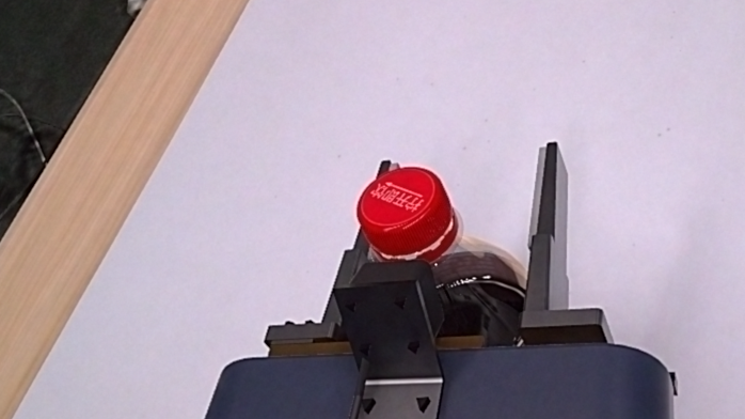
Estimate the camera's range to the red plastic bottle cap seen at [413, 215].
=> approximately 291 millimetres
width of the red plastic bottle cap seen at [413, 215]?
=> approximately 29 millimetres
